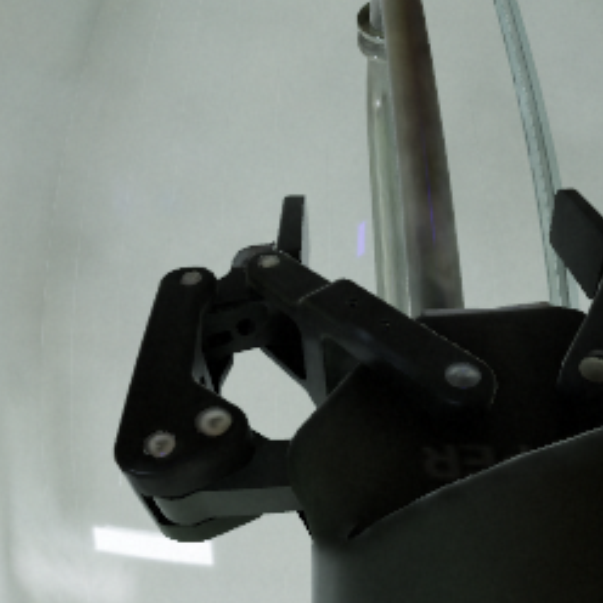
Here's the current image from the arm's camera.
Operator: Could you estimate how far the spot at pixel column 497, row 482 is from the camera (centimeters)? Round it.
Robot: 4 cm or so.
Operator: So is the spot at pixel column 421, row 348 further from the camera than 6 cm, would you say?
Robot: yes
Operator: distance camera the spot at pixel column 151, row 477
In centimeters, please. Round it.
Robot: Its depth is about 7 cm.
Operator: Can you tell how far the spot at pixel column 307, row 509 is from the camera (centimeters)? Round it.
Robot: Maybe 7 cm.
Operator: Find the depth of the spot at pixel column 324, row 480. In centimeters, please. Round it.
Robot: Depth: 7 cm.
